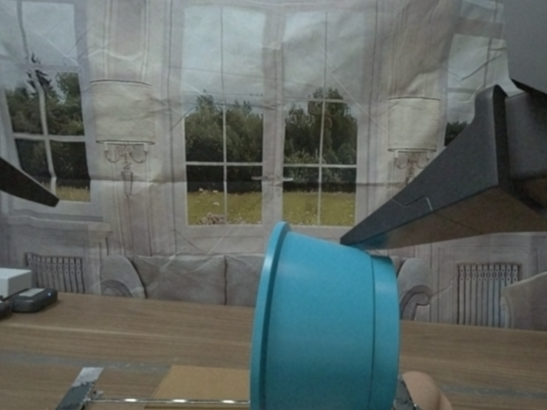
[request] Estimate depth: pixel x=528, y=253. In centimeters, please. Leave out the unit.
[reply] 72.3
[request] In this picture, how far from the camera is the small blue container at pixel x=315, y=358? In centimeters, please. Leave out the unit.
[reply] 10.3
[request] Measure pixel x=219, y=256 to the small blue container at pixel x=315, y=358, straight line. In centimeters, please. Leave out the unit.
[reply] 66.2
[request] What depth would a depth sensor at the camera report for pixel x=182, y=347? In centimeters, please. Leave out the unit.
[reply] 56.2
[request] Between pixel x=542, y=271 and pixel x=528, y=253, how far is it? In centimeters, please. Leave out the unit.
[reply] 4.6
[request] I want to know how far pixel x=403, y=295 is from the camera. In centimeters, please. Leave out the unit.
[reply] 75.0
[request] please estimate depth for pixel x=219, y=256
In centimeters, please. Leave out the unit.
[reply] 75.1
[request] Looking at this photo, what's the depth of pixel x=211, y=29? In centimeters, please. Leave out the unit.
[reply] 67.4
